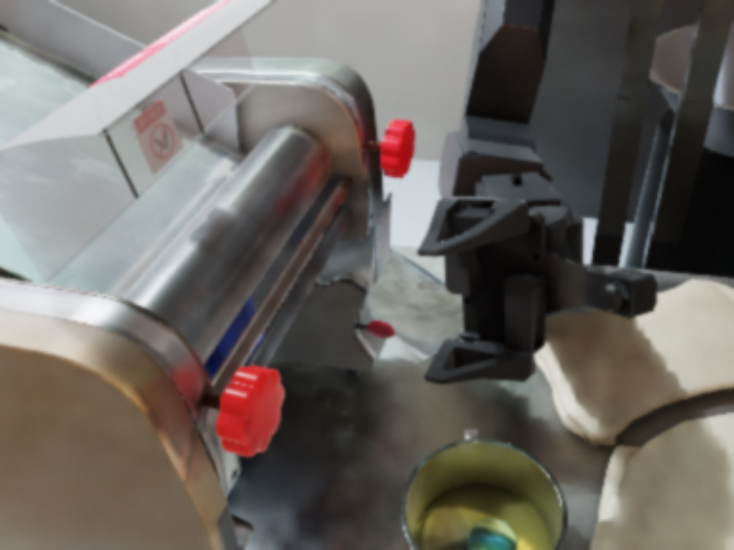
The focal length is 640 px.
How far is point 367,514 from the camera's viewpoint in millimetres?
610

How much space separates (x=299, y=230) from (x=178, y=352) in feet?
0.958

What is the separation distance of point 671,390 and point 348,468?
0.338 metres

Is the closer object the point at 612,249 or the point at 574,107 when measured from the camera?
the point at 612,249

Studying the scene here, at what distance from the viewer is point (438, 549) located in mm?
564

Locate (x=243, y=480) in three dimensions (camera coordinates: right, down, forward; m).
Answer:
(-0.125, 0.208, 0.654)

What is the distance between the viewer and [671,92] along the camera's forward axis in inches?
53.28

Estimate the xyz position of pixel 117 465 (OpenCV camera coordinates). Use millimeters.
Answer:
(-135, 103, 350)

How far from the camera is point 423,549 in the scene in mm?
566

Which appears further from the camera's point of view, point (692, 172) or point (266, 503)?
point (692, 172)

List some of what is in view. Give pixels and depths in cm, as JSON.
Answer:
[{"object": "steel cup", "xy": [528, 499], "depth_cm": 58.7}, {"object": "pale dough sheet", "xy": [606, 380], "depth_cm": 67.0}]

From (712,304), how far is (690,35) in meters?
1.114

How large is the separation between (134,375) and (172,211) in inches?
8.41

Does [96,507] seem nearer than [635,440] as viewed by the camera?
Yes

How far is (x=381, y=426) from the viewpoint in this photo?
68.6 centimetres

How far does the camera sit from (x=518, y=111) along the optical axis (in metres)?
0.832

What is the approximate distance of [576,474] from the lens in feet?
2.027

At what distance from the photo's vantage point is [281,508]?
24.60 inches
